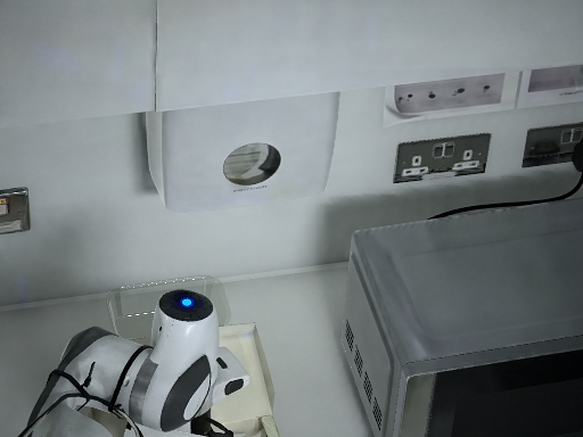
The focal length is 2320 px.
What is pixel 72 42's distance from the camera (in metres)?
2.802

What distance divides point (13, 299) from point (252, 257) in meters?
0.371

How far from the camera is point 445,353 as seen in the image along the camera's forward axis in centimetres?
316.3

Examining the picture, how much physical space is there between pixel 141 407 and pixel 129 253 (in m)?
0.634

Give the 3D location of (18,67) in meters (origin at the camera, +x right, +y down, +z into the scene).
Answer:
(-0.330, -0.183, 2.811)

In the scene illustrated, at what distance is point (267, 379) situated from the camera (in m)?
3.262

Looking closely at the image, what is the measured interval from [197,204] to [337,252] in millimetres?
390

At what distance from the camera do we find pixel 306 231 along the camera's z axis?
3.556 metres

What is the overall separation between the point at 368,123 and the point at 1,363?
650mm

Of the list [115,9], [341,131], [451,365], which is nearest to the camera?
[115,9]

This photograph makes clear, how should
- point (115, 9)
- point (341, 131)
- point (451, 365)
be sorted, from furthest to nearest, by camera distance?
point (341, 131), point (451, 365), point (115, 9)

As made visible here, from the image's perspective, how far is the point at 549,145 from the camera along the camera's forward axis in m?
3.534

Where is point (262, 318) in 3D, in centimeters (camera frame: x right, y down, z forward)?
(-4.4, 15.2, 353.8)

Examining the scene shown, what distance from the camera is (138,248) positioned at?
3.500 m

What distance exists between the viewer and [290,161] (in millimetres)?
3257

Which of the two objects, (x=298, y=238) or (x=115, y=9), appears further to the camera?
(x=298, y=238)

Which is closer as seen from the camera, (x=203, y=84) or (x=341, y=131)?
(x=203, y=84)

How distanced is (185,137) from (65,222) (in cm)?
33.2

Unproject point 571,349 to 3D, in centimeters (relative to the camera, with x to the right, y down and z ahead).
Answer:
(38.3, 18.0, 317.9)

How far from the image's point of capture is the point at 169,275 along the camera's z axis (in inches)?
140.07

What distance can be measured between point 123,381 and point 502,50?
64.1 centimetres

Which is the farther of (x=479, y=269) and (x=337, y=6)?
(x=479, y=269)

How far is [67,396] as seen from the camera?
9.260 feet
